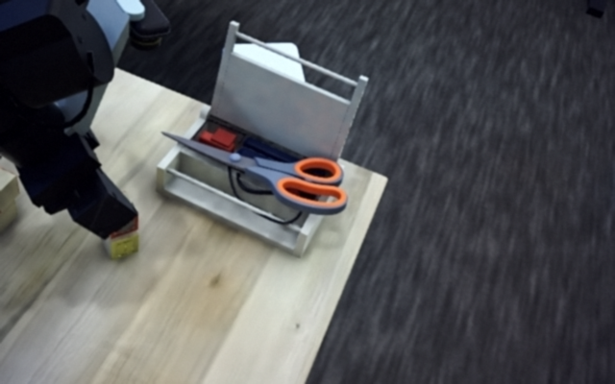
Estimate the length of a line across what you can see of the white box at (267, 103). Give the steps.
Physical size ≈ 16.2 cm
Opposite edges: (216, 82), (346, 136)
Size in pixels = sqrt((346 - 216)^2 + (136 - 82)^2) = 141 px
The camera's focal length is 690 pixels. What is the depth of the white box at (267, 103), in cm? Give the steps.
Distance from the camera = focal length * physical size / size in pixels = 690 * 16.2 / 141 = 79.3 cm
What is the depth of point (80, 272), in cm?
69.2
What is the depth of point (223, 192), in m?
0.785
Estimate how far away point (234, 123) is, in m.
0.804
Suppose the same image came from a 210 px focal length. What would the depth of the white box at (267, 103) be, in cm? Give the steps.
Distance from the camera = focal length * physical size / size in pixels = 210 * 16.2 / 141 = 24.1 cm
